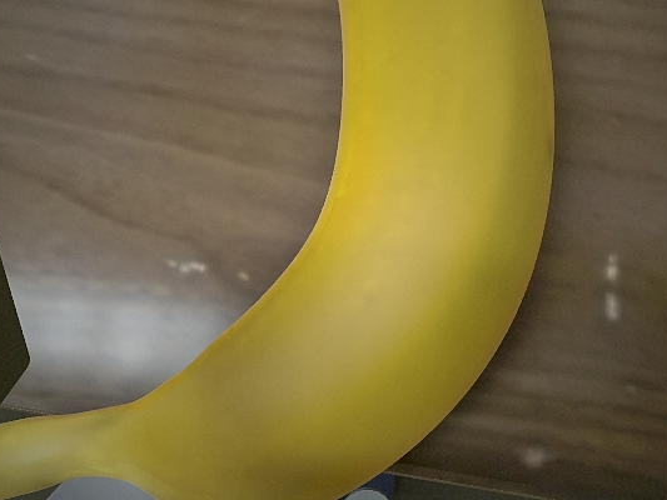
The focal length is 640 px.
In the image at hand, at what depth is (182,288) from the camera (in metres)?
0.13

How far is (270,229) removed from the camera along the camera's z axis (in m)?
0.13

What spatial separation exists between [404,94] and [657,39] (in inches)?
2.71

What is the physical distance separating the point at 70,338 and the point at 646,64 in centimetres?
13.2

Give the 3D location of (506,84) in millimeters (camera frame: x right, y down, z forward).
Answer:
(26, -25, 97)

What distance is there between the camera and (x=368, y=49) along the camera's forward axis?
103 millimetres

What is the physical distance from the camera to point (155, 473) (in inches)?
4.13

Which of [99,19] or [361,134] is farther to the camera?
[99,19]

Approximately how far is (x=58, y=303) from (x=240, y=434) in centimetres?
5.8

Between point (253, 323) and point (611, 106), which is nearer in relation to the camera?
point (253, 323)

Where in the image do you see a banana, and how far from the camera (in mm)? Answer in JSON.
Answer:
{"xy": [393, 280], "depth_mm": 96}

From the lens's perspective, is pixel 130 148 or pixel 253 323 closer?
pixel 253 323

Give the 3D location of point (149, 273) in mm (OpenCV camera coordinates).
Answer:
(-38, 5, 133)

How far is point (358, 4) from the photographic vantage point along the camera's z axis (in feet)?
0.35

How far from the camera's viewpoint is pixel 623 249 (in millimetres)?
128

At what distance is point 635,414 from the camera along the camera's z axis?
124 millimetres

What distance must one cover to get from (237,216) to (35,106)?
5.2 cm

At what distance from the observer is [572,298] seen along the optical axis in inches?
5.02
